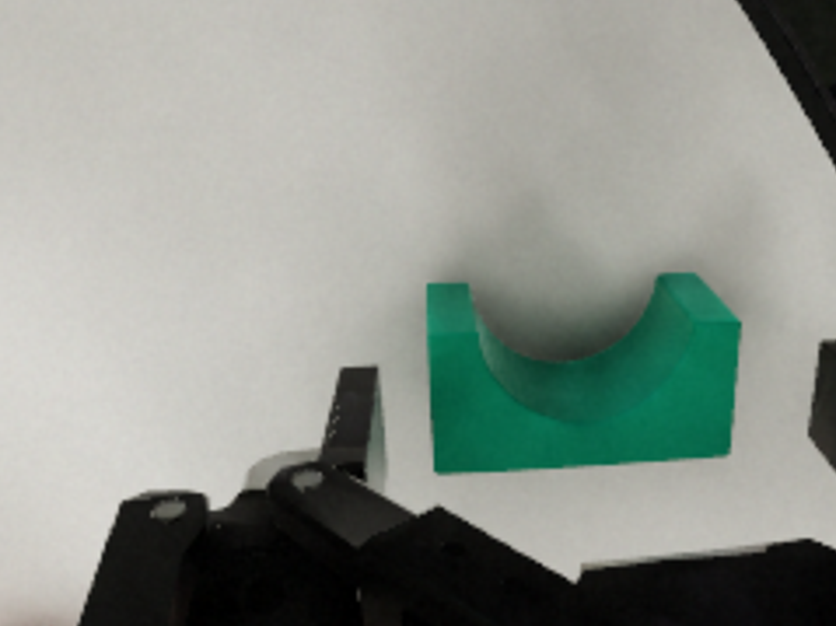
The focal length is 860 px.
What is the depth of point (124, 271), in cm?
18.3
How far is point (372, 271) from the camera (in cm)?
18.3
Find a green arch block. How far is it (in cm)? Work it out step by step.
Position in the image: (690, 361)
Opposite edges: (430, 380), (737, 366)
Apparent size = √((737 − 430)² + (380 − 366)²) = 307 px
Physical size ≈ 5.9 cm
Depth = focal length × physical size ÷ apparent size = 860 × 5.9 ÷ 307 = 16.5 cm
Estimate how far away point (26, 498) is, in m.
0.207
